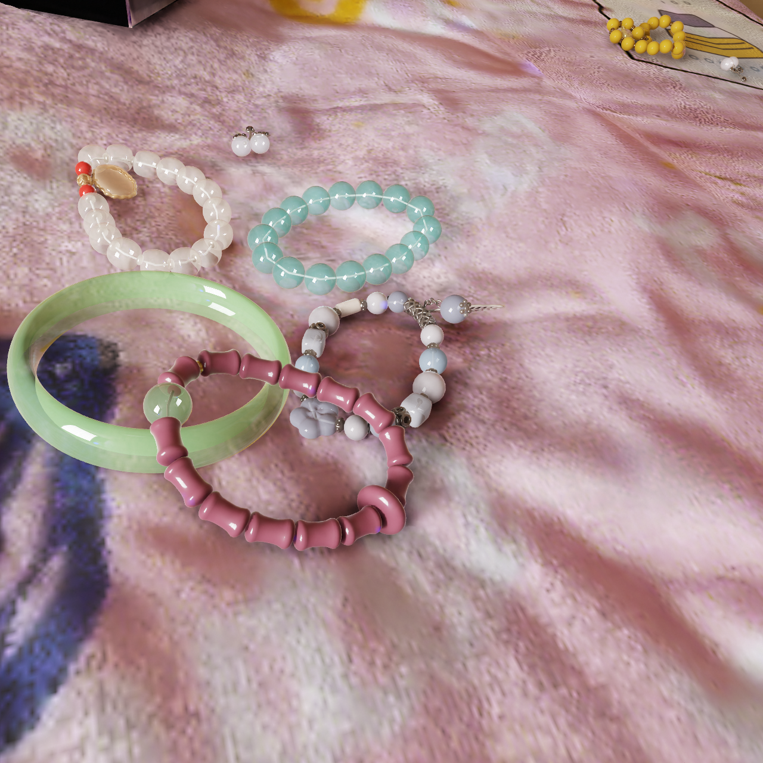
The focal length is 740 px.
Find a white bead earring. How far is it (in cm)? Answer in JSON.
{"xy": [244, 143], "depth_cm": 29.8}
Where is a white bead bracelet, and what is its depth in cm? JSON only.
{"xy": [105, 174], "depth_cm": 26.6}
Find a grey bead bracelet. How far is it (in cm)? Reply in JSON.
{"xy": [433, 362], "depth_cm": 22.9}
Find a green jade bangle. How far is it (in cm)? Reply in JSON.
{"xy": [51, 414], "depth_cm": 18.1}
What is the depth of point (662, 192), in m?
0.33
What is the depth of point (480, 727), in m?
0.16
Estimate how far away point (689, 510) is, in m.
0.21
